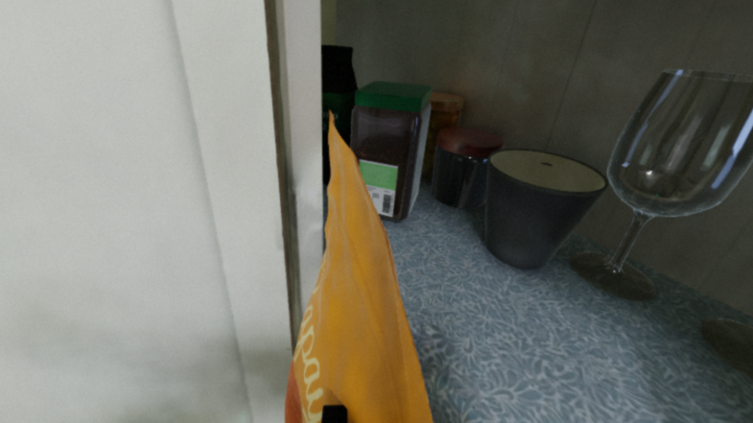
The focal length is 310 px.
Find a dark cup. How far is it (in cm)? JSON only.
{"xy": [522, 200], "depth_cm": 27.4}
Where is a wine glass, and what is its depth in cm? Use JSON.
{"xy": [660, 156], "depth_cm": 23.5}
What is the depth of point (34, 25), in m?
0.150
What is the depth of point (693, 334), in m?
0.254
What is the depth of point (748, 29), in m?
0.239
